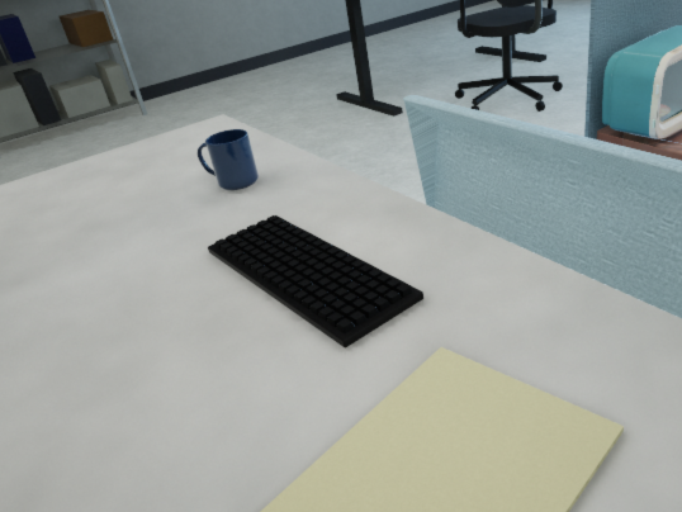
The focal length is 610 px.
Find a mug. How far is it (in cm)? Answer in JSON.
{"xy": [227, 150], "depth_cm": 111.7}
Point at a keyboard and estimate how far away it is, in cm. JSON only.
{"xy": [323, 281], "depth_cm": 80.9}
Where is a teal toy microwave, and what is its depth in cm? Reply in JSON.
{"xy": [675, 58], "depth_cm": 98.5}
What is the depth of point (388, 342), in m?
0.71
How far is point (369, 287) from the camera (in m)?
0.79
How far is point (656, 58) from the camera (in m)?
0.99
